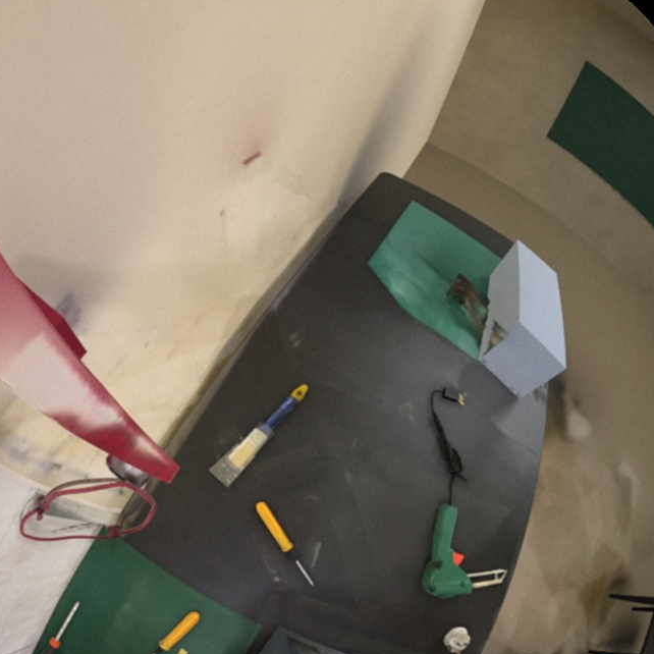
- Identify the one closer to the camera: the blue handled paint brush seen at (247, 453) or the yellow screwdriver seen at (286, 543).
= yellow screwdriver
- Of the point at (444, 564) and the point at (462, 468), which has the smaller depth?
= point at (444, 564)
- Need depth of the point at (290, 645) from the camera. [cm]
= 30.9
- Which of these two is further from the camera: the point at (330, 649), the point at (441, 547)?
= point at (441, 547)
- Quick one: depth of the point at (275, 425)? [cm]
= 57.4
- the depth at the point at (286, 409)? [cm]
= 59.5
